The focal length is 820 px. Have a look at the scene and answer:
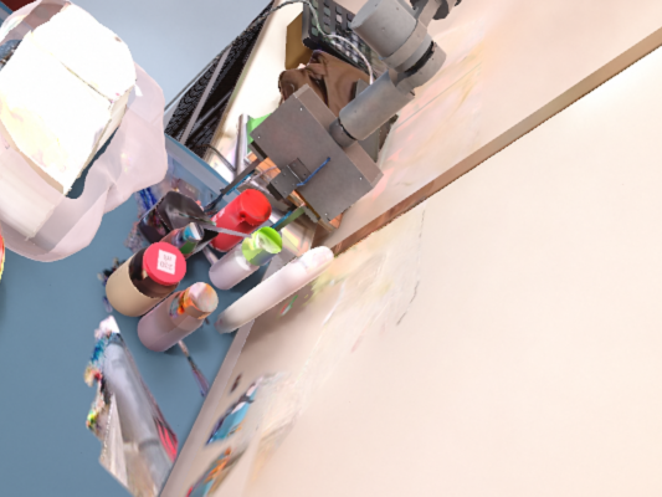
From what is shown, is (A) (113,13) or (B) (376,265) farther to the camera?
(A) (113,13)

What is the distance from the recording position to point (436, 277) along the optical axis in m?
0.787

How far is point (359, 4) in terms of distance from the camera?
96.53 inches

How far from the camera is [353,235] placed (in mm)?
1030

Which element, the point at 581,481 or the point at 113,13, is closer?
the point at 581,481

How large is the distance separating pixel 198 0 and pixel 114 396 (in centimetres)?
179.2

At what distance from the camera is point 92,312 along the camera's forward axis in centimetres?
92.9

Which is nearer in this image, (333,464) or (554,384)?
(554,384)

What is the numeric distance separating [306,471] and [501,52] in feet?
2.545

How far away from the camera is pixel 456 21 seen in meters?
1.553

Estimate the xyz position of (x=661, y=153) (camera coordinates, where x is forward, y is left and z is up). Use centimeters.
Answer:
(62.3, -25.5, 7.3)

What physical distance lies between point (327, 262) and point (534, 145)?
0.275 metres

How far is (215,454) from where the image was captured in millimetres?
943

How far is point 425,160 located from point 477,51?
25.3cm

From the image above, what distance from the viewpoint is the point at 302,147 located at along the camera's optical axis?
966 millimetres

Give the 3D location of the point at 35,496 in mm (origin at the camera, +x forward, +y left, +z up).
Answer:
(803, 287, -241)

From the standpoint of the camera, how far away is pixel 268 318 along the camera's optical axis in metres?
1.089
